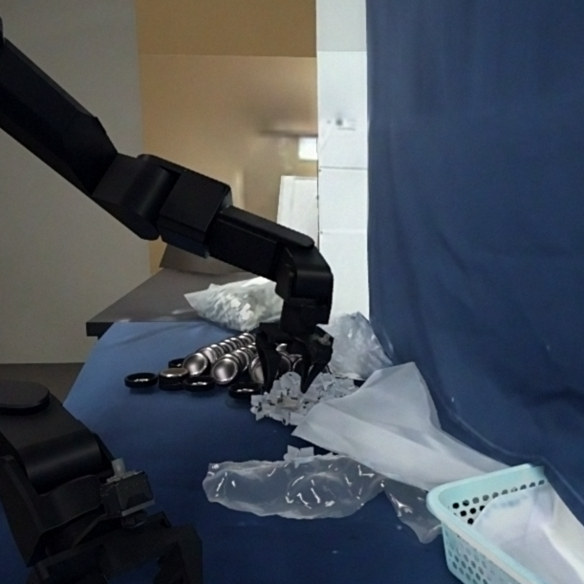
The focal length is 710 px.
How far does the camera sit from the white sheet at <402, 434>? around 92.7 centimetres
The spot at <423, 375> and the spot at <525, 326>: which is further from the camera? the spot at <423, 375>
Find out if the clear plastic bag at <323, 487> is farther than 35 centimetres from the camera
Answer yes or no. yes
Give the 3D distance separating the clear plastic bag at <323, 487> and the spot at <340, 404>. around 19.6 centimetres
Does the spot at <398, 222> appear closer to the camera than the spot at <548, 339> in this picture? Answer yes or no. no
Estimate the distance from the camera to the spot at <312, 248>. around 109.3 centimetres
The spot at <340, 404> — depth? around 103.3 centimetres
